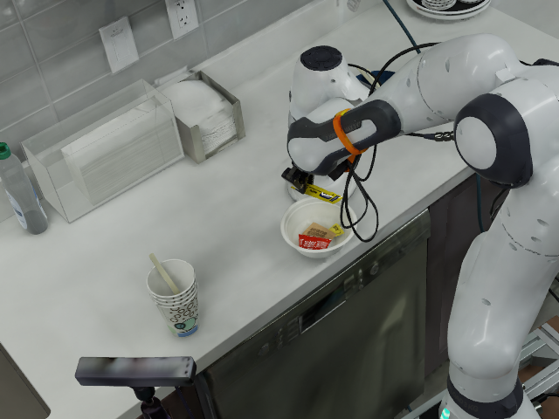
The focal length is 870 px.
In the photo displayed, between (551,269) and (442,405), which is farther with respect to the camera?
(442,405)

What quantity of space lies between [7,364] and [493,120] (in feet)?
4.043

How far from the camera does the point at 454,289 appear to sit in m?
2.249

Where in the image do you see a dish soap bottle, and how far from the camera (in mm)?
[17, 190], 1768 mm

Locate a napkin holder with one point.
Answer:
(194,145)

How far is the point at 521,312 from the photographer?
121.5 centimetres

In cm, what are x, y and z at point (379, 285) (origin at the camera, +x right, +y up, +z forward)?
(21.8, -16.5, 190.5)

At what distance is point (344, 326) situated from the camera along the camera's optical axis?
6.226 feet

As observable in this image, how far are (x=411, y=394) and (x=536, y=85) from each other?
1.409 meters

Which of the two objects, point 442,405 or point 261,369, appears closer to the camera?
point 442,405

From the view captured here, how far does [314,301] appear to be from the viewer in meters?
1.751

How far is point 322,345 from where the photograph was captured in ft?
6.164

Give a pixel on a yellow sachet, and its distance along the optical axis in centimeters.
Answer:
(310, 189), 170.9 centimeters

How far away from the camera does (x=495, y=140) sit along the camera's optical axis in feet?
3.422

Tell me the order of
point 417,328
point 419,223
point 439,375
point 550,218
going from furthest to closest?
point 439,375, point 417,328, point 419,223, point 550,218

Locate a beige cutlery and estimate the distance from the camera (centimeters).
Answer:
(175,287), 159.4 centimeters

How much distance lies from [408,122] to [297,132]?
0.212 metres

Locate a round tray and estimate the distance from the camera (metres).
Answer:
(448,13), 2.229 metres

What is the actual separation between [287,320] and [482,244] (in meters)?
0.588

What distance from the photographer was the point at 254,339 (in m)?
1.693

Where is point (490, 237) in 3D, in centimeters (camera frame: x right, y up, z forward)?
(29.0, -3.9, 120.1)

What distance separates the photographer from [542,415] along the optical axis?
1.608m
